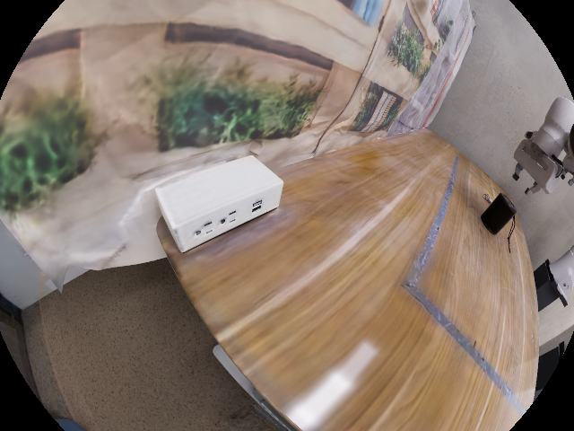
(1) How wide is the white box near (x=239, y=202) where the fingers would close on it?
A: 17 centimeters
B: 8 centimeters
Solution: B
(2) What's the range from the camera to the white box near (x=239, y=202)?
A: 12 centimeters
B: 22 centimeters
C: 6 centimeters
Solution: B
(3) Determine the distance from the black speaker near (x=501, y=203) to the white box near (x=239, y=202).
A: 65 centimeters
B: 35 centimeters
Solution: A
